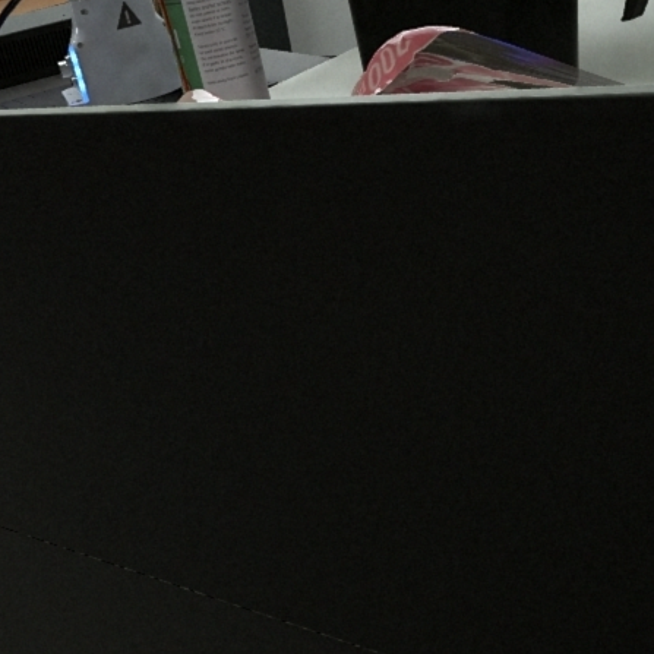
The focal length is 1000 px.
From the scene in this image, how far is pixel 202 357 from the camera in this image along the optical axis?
0.852ft

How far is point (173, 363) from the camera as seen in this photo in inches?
10.52

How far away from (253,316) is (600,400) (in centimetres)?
8.6

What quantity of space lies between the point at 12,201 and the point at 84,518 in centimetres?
11.3

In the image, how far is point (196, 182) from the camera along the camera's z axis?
23.3 cm

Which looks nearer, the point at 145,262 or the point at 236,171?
the point at 236,171

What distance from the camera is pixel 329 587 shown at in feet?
0.897

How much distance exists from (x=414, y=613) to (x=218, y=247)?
0.107 metres

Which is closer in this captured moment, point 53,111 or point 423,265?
point 423,265

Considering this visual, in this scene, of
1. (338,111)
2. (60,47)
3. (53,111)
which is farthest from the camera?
(60,47)

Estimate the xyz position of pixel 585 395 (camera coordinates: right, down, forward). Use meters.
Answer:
(0.052, 0.014, 0.201)

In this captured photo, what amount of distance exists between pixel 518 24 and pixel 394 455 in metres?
0.564

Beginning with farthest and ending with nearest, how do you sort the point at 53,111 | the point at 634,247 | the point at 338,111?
the point at 53,111 > the point at 338,111 > the point at 634,247

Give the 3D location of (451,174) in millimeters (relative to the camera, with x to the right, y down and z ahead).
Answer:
(24, -29, 195)

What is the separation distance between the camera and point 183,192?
0.776 ft

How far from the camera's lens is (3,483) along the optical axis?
34.9 centimetres

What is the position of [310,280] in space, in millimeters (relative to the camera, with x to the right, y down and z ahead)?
(-4, -11, 227)

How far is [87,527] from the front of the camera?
33.1 centimetres

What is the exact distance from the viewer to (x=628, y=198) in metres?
0.178

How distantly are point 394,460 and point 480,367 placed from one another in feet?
0.126

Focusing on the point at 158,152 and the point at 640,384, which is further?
the point at 158,152

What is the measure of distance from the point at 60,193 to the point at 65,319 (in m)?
0.041

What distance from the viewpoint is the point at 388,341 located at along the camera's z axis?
0.730 feet
